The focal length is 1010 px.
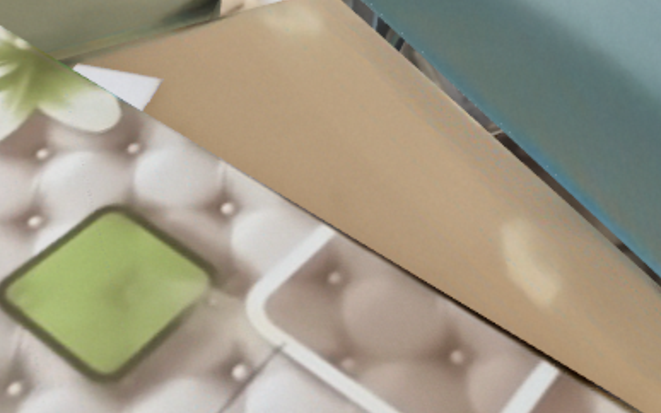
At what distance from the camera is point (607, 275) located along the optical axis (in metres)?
0.455

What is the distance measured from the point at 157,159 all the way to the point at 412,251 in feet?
0.394

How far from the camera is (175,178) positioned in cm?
44.2

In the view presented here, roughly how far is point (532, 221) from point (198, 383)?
18.3cm

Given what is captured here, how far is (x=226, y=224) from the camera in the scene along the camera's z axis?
1.397 feet

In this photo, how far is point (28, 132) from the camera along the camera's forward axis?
45.3cm

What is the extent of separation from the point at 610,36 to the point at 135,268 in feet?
0.855

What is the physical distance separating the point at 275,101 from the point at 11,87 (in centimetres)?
13.3

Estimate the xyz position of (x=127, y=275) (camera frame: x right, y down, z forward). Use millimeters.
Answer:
(-81, 28, 401)

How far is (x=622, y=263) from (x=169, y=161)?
0.671 feet

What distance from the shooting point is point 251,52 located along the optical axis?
54.5 cm

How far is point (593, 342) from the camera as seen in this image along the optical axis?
429 millimetres

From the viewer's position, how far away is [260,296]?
1.316 ft

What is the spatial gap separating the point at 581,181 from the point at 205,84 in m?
0.341

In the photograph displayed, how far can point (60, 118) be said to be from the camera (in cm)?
46.1

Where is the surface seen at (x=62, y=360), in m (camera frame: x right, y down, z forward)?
(-0.099, 0.057, 0.370)

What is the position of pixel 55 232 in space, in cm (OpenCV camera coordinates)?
(-11.3, 1.1, 41.3)

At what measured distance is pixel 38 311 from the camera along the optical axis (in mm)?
384
